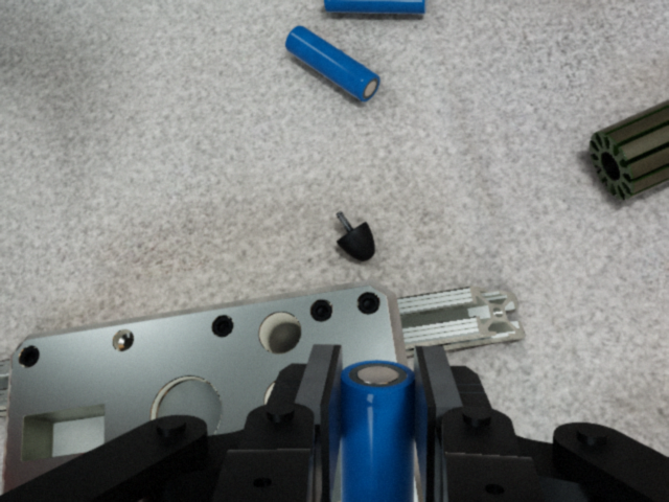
Projected onto the approach axis, the distance from the fingertips to the stator seen at (641,147) comes to 19.5 cm.
The lateral correction needed for the stator seen at (641,147) is to the right.
Centering the tool tip on the small black knob seen at (363,240) calls for a sideways translation of 0.8 cm to the left.
To be aimed dead at the stator seen at (641,147), I should move in my camera view up.
